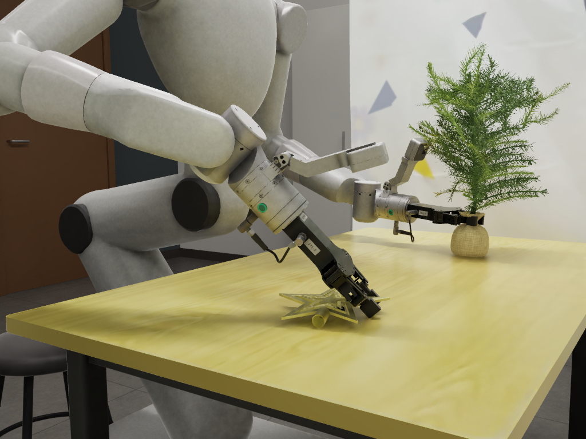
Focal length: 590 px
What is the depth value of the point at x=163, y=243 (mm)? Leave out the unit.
1230
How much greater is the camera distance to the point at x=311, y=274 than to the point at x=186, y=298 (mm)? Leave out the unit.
156
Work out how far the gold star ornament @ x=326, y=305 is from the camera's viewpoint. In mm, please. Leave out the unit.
709
